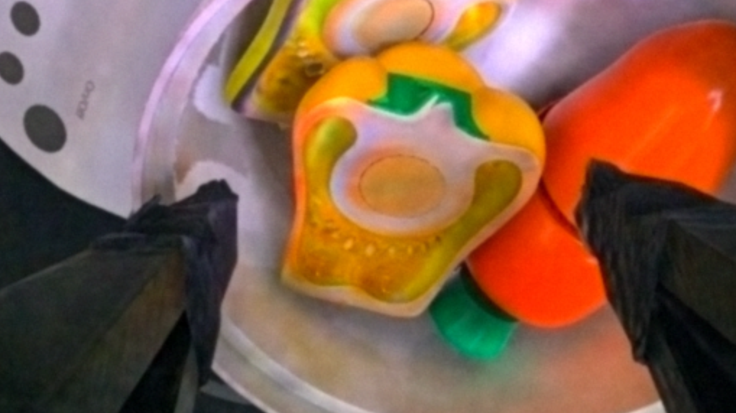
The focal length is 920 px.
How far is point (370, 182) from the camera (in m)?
0.170
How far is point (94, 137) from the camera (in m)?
0.219
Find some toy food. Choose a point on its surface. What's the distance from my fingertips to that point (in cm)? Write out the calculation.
Where the fingertips would meet: at (405, 187), depth ≈ 14.6 cm
Toy food: at (438, 184), depth ≈ 16.9 cm
Ahead = object depth - fingertip depth = 16.9 - 14.6 = 2.3 cm
Right of the fingertips ≈ 0.8 cm
Down from the fingertips ≈ 0.2 cm
Distance = √(ahead² + right² + down²) = √(2.3² + 0.8² + 0.2²) = 2.4 cm
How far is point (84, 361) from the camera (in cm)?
8.3
